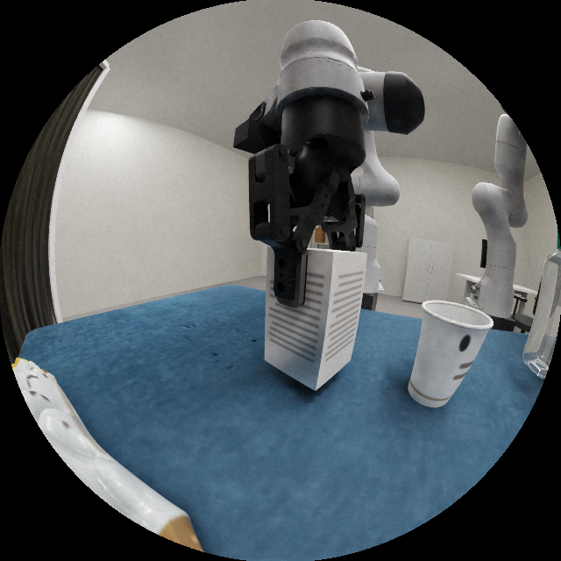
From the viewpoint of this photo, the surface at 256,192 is 109 mm away.
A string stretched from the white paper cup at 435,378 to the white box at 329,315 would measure 115 mm.
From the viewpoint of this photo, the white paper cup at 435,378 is 112 mm away.
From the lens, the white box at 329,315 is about 126 mm away.
